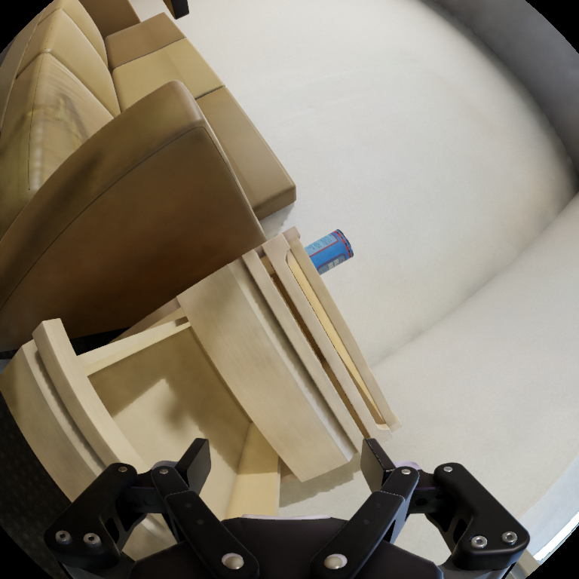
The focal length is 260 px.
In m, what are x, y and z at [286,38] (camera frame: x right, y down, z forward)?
(-0.014, -1.379, 0.930)

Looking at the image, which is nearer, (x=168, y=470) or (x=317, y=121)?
(x=168, y=470)

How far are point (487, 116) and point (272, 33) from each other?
1.300 metres

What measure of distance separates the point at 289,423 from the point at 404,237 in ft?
2.696

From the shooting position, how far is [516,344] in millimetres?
464

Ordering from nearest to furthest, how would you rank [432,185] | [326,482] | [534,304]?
[326,482] < [534,304] < [432,185]

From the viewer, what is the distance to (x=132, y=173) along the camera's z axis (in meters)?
0.205

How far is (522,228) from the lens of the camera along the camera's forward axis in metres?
0.907

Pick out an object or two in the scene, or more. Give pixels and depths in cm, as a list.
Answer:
- drawer (255,340): 36.0 cm

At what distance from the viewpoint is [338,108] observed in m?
0.924

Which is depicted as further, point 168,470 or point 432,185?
point 432,185

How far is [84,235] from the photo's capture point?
23.6cm

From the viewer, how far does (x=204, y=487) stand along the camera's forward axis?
1.038ft

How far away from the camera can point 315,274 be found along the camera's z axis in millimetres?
376

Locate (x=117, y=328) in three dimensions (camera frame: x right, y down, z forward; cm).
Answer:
(-56.9, 12.8, 71.2)

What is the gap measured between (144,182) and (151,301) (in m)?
0.547

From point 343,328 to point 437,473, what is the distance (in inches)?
12.07

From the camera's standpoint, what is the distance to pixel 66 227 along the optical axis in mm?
203
